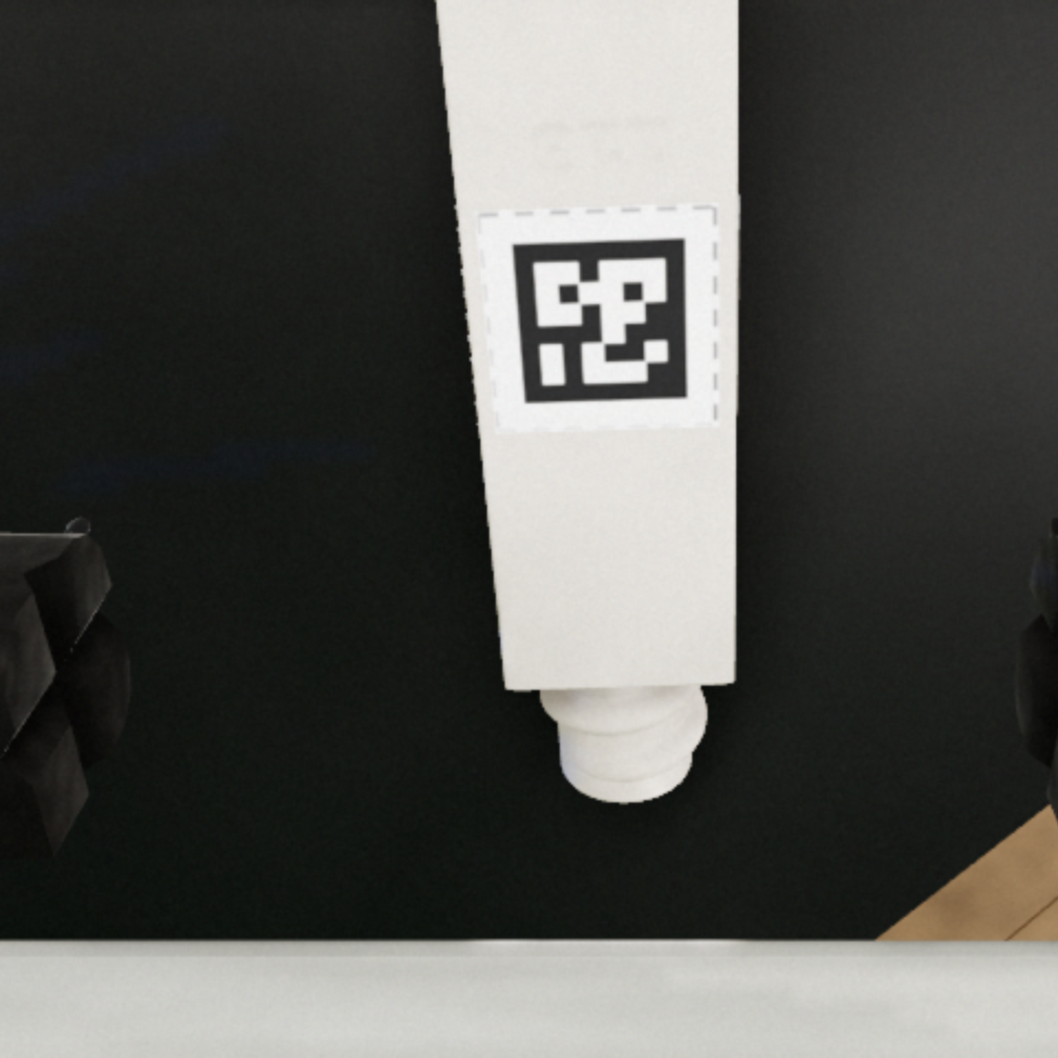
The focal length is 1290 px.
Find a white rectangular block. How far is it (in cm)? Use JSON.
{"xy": [594, 560], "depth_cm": 16.5}
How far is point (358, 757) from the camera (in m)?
0.221
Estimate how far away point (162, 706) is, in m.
0.216
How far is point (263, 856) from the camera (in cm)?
23.2
